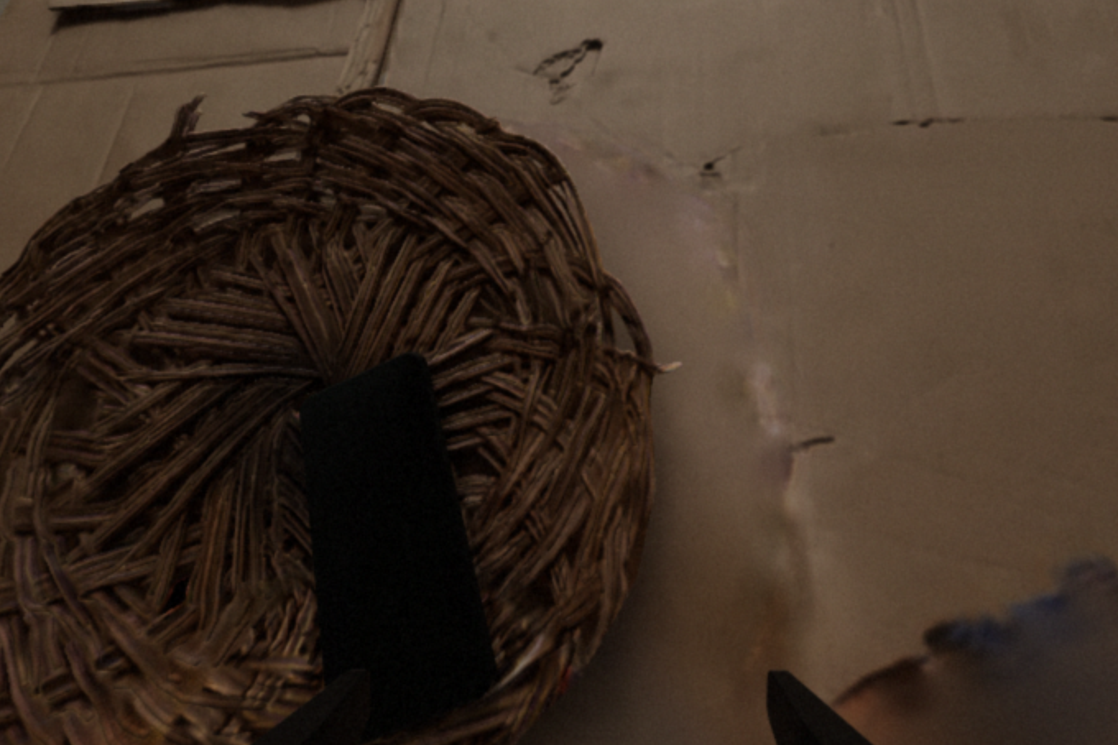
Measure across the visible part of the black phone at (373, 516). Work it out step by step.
Real size ≈ 16.9 cm
Edges: (343, 381), (421, 721)
Size in the image = √((421 - 343)² + (721 - 381)²) = 349 px
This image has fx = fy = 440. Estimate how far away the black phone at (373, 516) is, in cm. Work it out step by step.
Distance from the camera = focal length × real size / size in the image = 440 × 16.9 / 349 = 21.3 cm
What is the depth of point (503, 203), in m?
0.263
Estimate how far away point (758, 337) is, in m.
0.264
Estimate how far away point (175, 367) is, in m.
0.280
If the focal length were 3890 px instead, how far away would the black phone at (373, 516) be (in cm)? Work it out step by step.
Distance from the camera = focal length × real size / size in the image = 3890 × 16.9 / 349 = 188.4 cm
